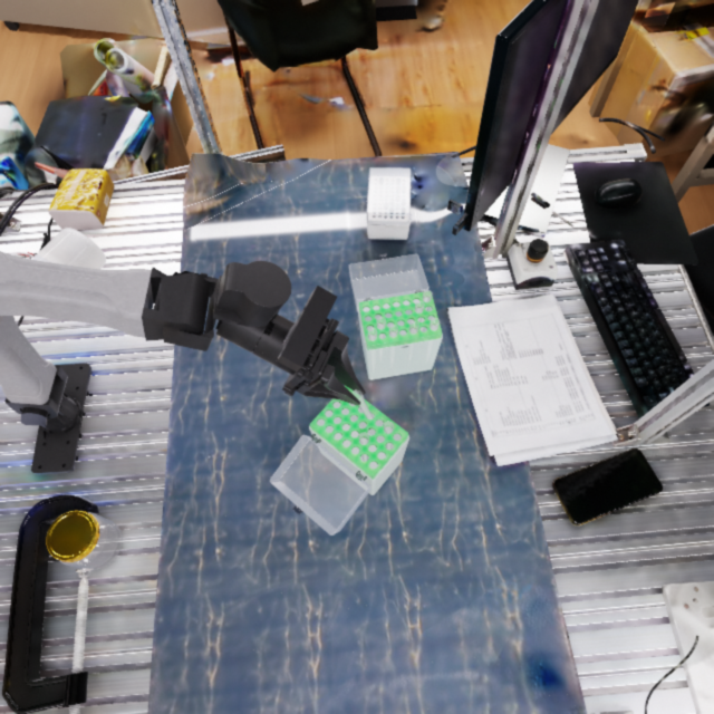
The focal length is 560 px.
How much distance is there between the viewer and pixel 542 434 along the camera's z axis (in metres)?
0.934

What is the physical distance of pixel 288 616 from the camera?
831 mm

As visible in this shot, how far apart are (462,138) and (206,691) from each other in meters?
2.116

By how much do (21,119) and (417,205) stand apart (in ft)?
4.151

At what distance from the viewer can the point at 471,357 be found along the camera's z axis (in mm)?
1007

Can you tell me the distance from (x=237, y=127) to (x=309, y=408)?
5.808ft

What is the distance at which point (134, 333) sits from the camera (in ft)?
2.070

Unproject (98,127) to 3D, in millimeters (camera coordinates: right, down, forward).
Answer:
(-796, -707, 1728)

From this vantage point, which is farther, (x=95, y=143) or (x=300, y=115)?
(x=300, y=115)

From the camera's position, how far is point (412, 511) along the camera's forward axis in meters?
0.895

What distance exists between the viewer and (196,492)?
0.917m

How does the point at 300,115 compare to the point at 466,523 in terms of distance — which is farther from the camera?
the point at 300,115

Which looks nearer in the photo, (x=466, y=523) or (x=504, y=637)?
(x=504, y=637)

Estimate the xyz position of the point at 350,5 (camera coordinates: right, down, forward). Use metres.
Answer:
(-0.022, -1.258, 2.004)

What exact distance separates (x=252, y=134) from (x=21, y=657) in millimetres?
2035

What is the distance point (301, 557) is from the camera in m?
0.868

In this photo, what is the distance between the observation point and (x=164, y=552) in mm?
876
